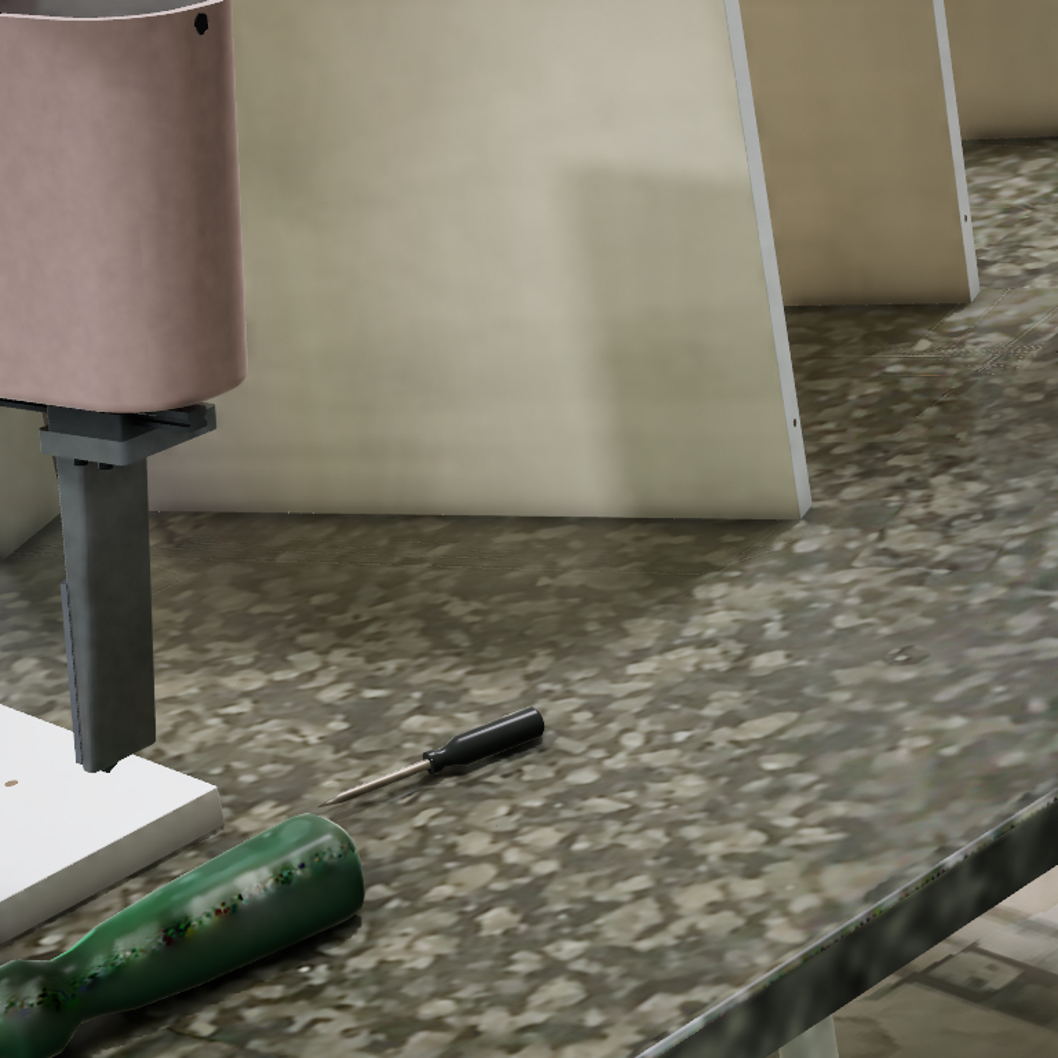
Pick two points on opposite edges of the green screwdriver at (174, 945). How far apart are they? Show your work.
Physical size ≈ 2.6 cm
Opposite edges: (150, 892), (194, 986)
Size in the image = sqrt((194 - 150)^2 + (986 - 892)^2) = 104 px
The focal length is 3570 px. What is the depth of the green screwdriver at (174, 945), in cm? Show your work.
Distance from the camera = focal length * physical size / size in the image = 3570 * 2.6 / 104 = 89.2 cm
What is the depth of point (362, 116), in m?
1.135
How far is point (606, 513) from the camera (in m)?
1.161
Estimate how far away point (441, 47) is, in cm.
111.4
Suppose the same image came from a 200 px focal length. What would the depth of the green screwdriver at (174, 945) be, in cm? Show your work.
Distance from the camera = focal length * physical size / size in the image = 200 * 2.6 / 104 = 5.0 cm
